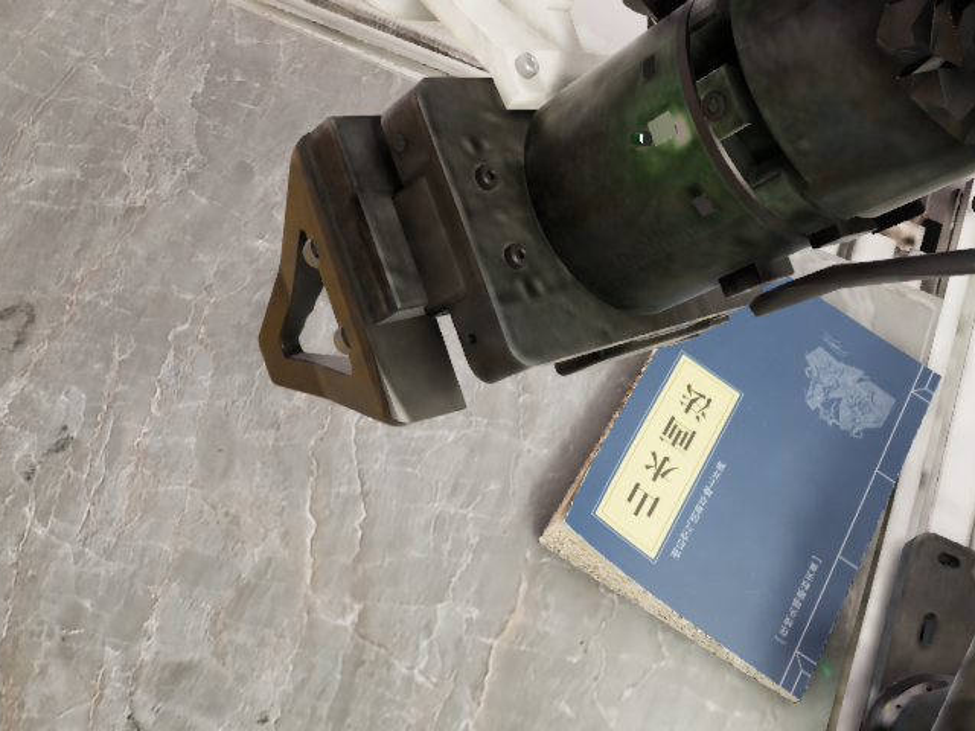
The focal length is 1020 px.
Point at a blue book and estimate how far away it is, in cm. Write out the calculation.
Position in the image: (696, 494)
Opposite edges: (627, 392), (871, 538)
Size in the image = √((871 − 627)² + (538 − 392)²) = 284 px
Actual size ≈ 13.1 cm
Distance from the camera = focal length × actual size / size in the image = 1020 × 13.1 / 284 = 47.0 cm
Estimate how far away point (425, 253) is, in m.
0.217
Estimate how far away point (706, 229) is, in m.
0.202
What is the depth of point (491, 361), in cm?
21.0
